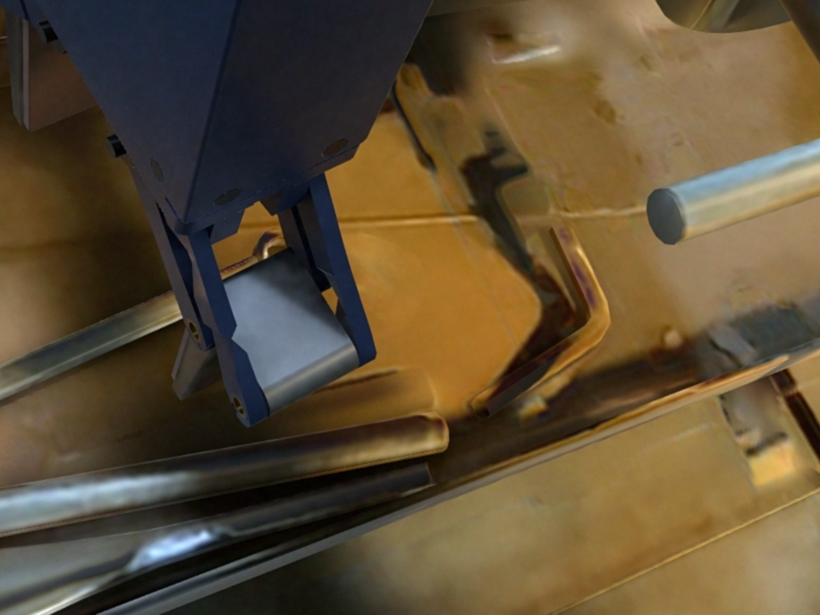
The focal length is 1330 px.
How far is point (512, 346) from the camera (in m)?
0.455
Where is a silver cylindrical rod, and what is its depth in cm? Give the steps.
Pixel: (681, 200)
Edge pixels: (729, 166), (747, 220)
Apparent size = sqrt((747 - 729)^2 + (220 - 166)^2) = 57 px
Real size: about 1.1 cm
Distance = focal length * real size / apparent size = 1330 * 1.1 / 57 = 25.7 cm
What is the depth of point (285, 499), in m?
0.393
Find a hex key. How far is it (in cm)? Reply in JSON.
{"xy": [484, 403], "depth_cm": 42.9}
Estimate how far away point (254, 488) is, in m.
0.396
